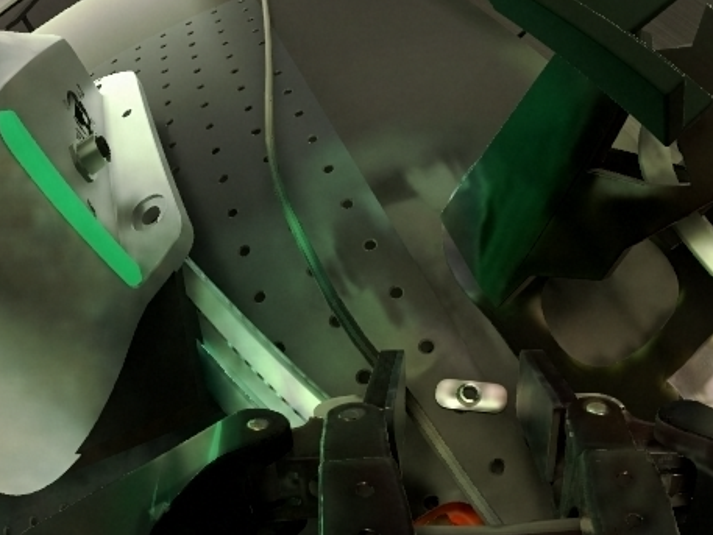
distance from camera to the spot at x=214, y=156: 22.8 centimetres
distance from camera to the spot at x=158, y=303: 14.5 centimetres
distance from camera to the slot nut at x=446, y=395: 14.2 centimetres
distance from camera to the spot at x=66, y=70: 15.3 centimetres
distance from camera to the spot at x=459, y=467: 11.2 centimetres
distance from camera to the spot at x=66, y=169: 12.1 centimetres
